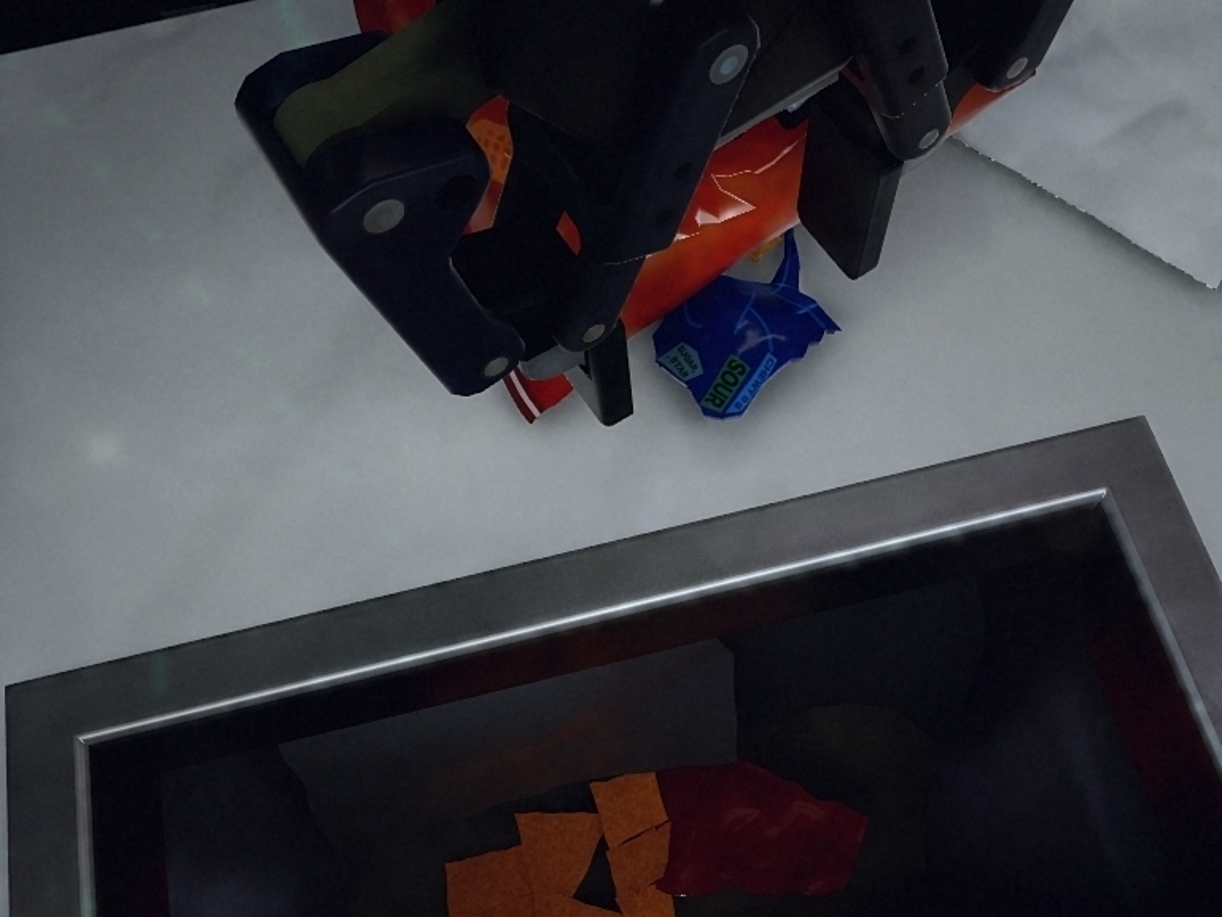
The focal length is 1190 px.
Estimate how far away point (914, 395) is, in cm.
30.8
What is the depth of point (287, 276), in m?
0.33
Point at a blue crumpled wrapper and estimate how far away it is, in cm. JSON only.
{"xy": [702, 352], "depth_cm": 30.2}
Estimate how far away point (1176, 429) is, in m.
0.30
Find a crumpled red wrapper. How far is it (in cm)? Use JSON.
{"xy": [772, 854], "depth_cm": 58.1}
